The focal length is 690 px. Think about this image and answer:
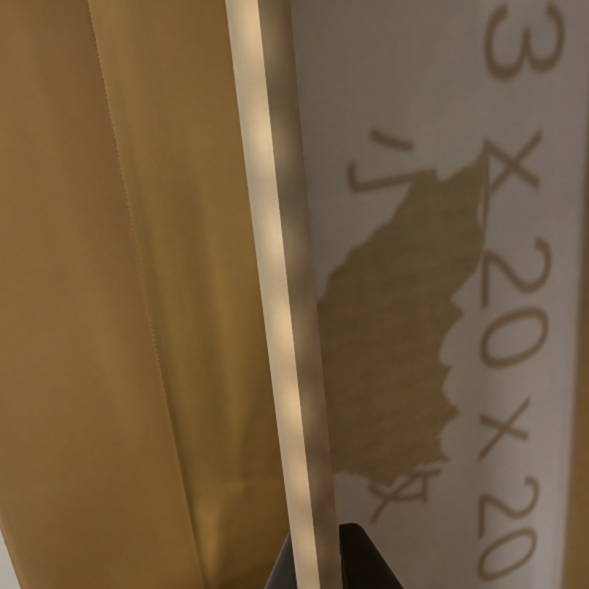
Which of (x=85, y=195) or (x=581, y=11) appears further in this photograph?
(x=85, y=195)

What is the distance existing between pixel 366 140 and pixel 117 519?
1.005ft

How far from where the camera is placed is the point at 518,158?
168mm

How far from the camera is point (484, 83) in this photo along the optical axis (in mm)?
157

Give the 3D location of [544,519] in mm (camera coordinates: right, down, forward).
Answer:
(80, 72, 217)

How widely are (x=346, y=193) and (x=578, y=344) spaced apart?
9.4 centimetres

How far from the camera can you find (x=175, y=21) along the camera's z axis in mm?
321

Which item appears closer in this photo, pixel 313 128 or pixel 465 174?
pixel 313 128

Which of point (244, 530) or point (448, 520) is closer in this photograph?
point (448, 520)

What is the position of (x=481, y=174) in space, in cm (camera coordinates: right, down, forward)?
(4.5, -2.9, 16.5)

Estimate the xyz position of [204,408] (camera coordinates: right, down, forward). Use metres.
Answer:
(-0.050, 0.064, 0.388)

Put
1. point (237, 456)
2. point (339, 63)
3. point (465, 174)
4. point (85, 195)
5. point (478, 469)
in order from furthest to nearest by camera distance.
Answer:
point (237, 456)
point (85, 195)
point (478, 469)
point (465, 174)
point (339, 63)

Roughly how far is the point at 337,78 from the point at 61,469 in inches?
11.39

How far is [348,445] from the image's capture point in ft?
0.565

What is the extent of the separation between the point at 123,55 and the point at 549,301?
22.3 cm

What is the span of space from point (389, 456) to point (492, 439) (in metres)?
0.035

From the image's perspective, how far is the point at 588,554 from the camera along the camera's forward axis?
0.234 meters

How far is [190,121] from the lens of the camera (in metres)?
0.338

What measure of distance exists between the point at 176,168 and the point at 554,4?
21.7 centimetres

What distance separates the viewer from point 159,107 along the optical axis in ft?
1.080

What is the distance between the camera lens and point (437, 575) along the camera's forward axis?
0.202 m

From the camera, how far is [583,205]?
0.183 m

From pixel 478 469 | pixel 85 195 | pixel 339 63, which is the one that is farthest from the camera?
pixel 85 195
